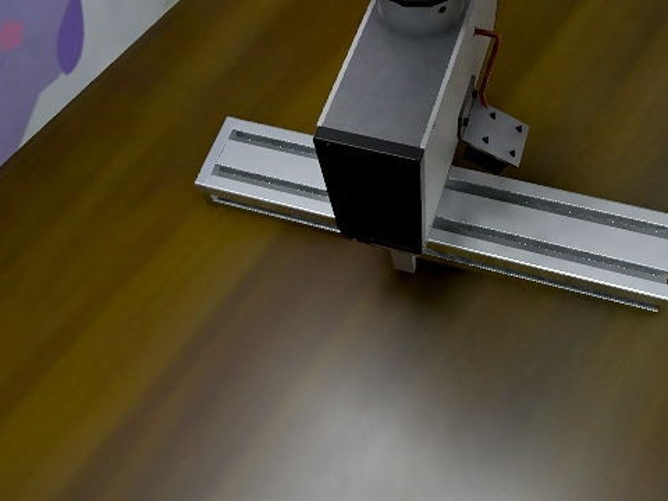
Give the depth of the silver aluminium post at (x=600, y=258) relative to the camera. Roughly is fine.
38 cm

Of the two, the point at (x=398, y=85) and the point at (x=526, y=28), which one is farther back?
The point at (x=526, y=28)

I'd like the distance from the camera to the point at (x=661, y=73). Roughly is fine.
46 cm

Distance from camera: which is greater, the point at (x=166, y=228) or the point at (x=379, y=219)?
The point at (x=166, y=228)

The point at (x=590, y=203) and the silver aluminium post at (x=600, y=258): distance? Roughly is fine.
4 cm

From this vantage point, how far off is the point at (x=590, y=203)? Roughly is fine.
39 cm

